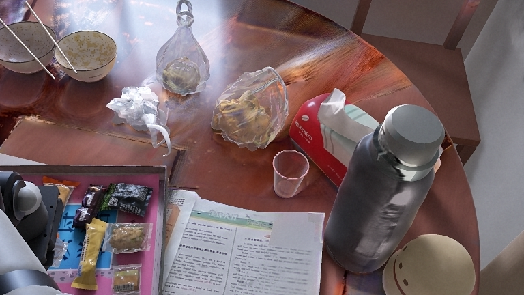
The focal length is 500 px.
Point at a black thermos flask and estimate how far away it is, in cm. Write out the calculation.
Position in the image: (381, 214)
Edges: (338, 190), (410, 226)
Span in the image = sqrt((410 - 338)^2 + (226 - 190)^2) = 80 px
True span: about 11.2 cm
Distance = focal length * true span / span in the image = 500 * 11.2 / 80 = 70.0 cm
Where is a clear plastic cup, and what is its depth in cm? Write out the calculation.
Position in the image: (297, 163)
Edges: (290, 150), (290, 196)
Span in the image = 196 - 150 = 46 px
True span: about 8.3 cm
Distance = focal length * true span / span in the image = 500 * 8.3 / 46 = 90.2 cm
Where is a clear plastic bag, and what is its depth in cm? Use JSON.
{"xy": [177, 65], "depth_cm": 95.1}
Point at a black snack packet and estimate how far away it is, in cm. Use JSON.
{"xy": [115, 194], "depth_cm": 80.7}
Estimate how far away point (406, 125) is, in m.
0.594
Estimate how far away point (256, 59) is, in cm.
108.9
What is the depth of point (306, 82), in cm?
106.0
